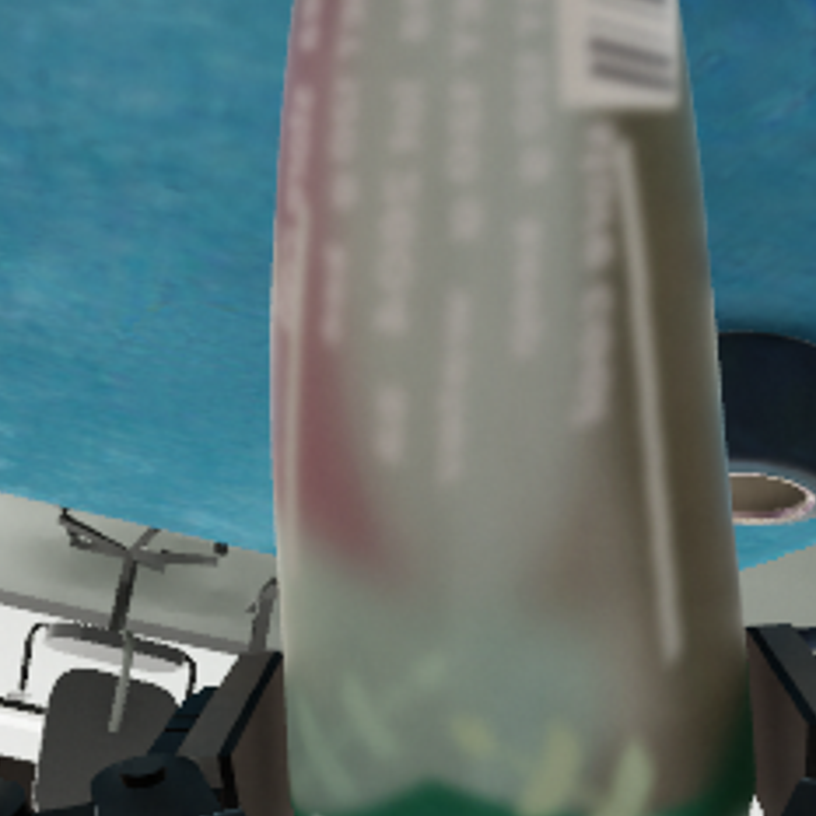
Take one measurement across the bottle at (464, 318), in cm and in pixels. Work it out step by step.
Physical size ≈ 5.7 cm
Opposite edges: (270, 329), (713, 305)
Apparent size = √((713 − 270)² + (329 − 305)²) = 444 px
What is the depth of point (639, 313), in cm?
12.7
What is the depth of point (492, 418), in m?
0.12
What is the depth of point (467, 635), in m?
0.12
